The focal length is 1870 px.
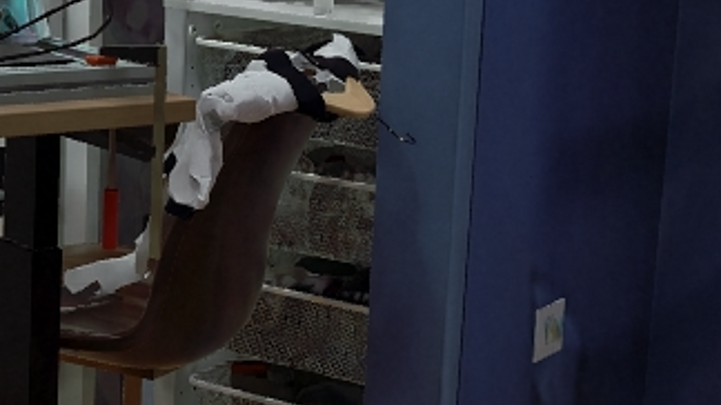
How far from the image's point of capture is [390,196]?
2708mm

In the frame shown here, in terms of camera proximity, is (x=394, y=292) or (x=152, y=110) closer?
(x=152, y=110)

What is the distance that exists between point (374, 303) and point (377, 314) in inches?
0.66

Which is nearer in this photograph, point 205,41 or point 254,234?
point 254,234

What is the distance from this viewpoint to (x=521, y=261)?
2870mm

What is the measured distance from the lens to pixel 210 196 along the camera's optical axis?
2.581 metres

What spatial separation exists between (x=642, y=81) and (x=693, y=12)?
0.175m

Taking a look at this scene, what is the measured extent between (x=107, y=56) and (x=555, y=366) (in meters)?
1.103

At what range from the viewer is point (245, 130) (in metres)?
2.557

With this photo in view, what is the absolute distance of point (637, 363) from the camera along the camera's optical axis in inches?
131.48

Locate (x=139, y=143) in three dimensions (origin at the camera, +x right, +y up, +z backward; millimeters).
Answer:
(-264, 70, -2229)

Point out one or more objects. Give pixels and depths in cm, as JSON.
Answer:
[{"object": "brown chair", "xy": [170, 321], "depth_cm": 261.5}, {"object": "wooden hanger", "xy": [350, 99], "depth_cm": 263.0}]

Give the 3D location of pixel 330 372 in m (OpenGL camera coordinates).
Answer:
(-0.050, -0.282, -3.097)

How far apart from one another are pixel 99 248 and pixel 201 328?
0.495 m

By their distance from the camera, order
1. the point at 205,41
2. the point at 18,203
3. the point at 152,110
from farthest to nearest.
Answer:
1. the point at 205,41
2. the point at 18,203
3. the point at 152,110

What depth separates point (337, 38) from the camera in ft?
9.204

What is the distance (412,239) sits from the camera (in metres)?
2.700

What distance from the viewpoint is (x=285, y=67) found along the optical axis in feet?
8.577
